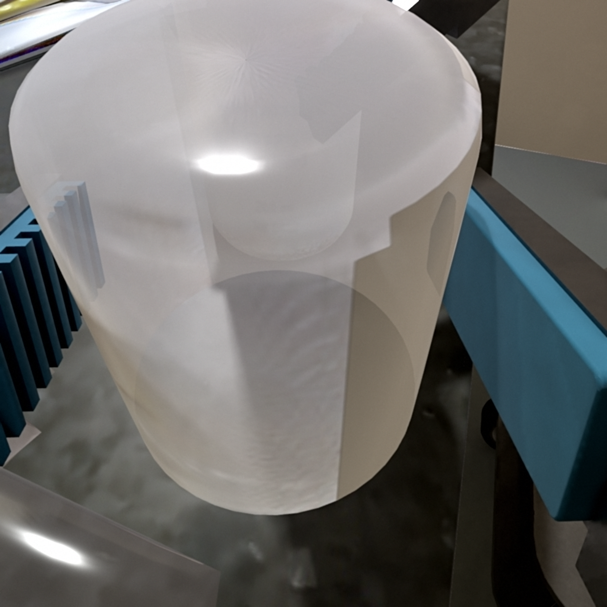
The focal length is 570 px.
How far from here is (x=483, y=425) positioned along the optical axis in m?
0.93

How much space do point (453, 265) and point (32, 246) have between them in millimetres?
51

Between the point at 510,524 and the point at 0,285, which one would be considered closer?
the point at 0,285

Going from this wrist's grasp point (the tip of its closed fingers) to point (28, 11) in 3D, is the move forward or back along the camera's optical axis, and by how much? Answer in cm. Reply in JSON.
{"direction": "forward", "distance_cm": 19.5}

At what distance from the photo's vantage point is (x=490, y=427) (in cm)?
92.5

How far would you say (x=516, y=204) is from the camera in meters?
0.07

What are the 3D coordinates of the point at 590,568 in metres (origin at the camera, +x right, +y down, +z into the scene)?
(0.024, 0.023, 0.049)

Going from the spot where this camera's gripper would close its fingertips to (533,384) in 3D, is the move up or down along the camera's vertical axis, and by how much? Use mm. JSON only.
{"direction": "down", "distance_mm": 19}

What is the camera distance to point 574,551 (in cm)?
51.9

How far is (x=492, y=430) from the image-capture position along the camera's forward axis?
3.061 feet

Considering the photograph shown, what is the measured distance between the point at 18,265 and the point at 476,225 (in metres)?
0.05

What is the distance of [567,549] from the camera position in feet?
1.71

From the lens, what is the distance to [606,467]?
0.04 m

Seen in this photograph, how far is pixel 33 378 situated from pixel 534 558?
56.5 cm

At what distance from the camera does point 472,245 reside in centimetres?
6.8

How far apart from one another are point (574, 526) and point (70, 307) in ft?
1.90

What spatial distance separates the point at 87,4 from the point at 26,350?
0.29 metres

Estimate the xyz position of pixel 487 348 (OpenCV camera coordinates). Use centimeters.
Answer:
(2.1, 0.5, 6.4)

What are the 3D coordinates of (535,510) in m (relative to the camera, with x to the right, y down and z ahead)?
(0.221, 0.196, 0.542)

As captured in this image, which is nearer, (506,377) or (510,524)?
(506,377)

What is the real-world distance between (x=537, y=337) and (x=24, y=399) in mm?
52

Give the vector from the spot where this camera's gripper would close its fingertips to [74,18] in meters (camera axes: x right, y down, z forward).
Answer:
(-0.109, -0.132, 0.201)

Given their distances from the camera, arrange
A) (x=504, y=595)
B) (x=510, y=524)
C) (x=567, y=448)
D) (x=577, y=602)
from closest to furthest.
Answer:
(x=567, y=448) < (x=577, y=602) < (x=504, y=595) < (x=510, y=524)

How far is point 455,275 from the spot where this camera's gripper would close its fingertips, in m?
0.03

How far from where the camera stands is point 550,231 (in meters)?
0.06

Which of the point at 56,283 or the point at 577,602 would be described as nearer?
the point at 56,283

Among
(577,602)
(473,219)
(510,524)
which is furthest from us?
(510,524)
